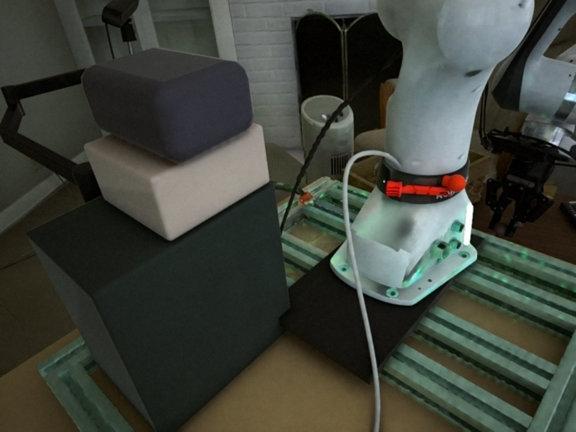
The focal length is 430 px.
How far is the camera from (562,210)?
3.341 ft

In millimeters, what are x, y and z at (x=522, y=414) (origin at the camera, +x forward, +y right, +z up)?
(441, 241, -204)

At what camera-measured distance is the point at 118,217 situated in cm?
44.4

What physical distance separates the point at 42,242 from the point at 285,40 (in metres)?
2.195

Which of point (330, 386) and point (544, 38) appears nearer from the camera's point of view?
point (330, 386)

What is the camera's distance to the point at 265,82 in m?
2.531

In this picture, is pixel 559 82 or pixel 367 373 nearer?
pixel 367 373

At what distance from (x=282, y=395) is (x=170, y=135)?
0.338 m

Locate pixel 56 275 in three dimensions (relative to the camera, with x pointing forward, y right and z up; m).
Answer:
(0.428, -0.230, -0.060)

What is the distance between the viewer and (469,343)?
51.7 centimetres

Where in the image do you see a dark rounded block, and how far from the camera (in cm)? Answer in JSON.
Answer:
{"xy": [197, 118], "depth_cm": 36.1}

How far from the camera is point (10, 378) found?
57.2 cm

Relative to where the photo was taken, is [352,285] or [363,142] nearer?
[352,285]

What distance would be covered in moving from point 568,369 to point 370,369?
0.716ft

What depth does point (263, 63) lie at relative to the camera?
246.9 cm

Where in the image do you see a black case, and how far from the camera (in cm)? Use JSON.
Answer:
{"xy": [161, 312], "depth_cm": 41.1}

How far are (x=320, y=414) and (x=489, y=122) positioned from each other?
1600 mm

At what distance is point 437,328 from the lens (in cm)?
54.1

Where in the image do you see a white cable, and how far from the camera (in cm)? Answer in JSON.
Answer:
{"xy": [352, 160], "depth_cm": 47.0}

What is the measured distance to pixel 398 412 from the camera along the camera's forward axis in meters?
0.489
